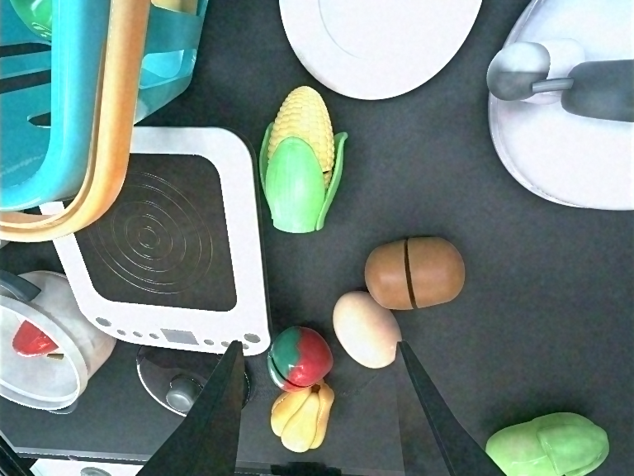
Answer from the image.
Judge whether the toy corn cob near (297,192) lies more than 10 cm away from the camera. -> yes
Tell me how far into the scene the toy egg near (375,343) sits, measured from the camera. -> 21.8 cm
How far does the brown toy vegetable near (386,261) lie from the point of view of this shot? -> 20.0 cm
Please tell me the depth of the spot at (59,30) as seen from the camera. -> 7.8 cm
